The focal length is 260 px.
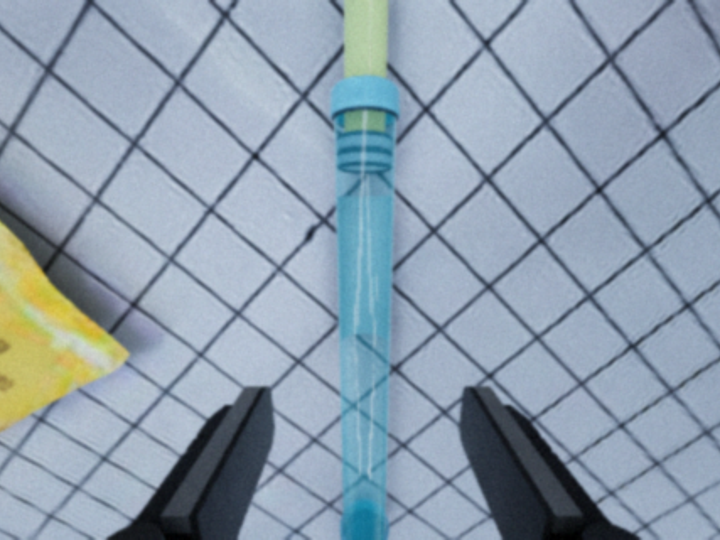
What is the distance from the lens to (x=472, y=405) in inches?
3.00

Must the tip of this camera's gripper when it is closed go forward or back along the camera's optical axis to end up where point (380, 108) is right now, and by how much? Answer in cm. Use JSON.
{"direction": "forward", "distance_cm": 2.2}

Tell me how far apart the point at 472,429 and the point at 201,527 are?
68 millimetres

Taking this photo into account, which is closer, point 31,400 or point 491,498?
point 491,498

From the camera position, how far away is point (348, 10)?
105mm

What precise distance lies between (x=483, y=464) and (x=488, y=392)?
0.02 metres

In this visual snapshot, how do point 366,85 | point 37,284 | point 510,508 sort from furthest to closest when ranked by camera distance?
point 37,284
point 366,85
point 510,508

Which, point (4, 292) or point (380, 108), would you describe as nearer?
point (380, 108)

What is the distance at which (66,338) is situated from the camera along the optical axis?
13.7cm

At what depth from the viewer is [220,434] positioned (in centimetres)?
6.3

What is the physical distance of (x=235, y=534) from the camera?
60 mm

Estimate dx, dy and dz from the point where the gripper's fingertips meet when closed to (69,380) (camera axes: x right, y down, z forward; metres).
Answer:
(-0.157, 0.014, 0.058)

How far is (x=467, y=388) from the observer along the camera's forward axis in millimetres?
80

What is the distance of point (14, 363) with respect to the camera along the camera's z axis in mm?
134

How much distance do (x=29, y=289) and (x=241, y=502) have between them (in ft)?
0.52

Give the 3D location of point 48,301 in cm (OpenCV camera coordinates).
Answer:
(-15.4, 1.6, 13.2)

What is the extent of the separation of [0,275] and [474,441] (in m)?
0.22

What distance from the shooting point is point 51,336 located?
136 millimetres

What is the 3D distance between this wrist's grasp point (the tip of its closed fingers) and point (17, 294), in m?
0.18

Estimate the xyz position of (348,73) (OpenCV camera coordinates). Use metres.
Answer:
(-0.004, -0.082, 0.109)

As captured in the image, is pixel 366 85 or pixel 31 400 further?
pixel 31 400

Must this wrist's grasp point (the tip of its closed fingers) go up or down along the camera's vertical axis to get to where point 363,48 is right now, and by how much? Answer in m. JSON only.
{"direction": "up", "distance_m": 0.134}

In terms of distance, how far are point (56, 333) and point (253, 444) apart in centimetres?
14.3

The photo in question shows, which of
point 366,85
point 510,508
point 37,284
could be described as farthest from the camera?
point 37,284

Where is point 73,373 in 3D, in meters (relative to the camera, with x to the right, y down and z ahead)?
(-0.152, 0.055, 0.141)

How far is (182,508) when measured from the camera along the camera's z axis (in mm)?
48
